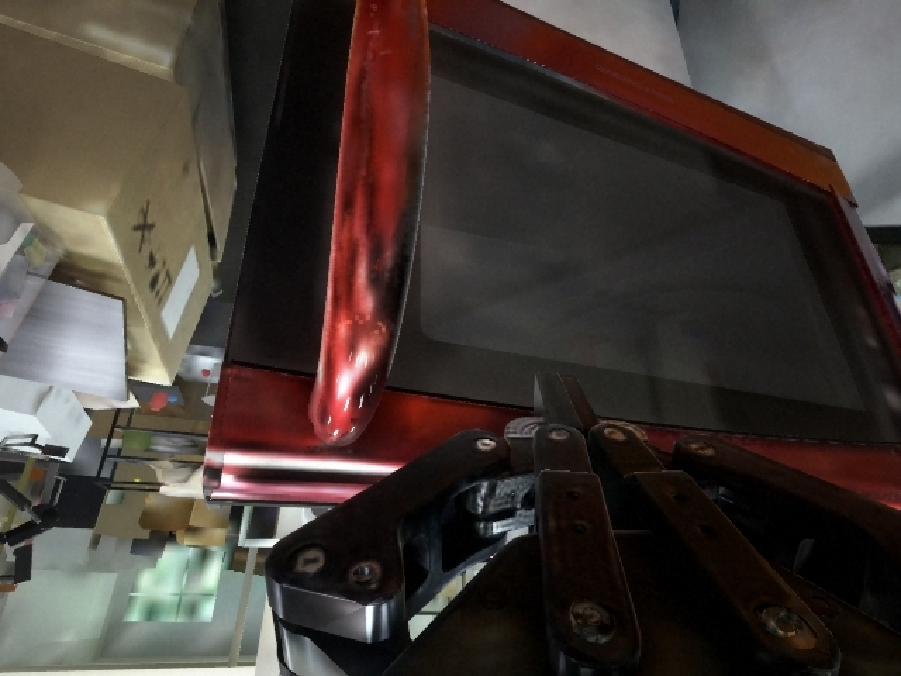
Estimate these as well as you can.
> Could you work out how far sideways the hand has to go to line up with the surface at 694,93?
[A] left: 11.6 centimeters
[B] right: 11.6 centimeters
B
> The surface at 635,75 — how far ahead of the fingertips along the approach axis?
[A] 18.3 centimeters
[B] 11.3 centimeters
A
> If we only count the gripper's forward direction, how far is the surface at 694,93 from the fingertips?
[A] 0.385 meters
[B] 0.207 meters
B
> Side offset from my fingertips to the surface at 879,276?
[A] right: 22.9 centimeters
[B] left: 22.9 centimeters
A
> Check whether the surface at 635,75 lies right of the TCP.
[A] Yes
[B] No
A
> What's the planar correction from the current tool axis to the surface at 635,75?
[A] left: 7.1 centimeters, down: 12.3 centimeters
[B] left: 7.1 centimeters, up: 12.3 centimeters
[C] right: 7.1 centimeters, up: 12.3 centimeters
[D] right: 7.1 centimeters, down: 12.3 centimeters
C
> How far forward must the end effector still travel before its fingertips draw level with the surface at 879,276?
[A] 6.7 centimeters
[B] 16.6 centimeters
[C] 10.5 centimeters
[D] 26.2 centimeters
B
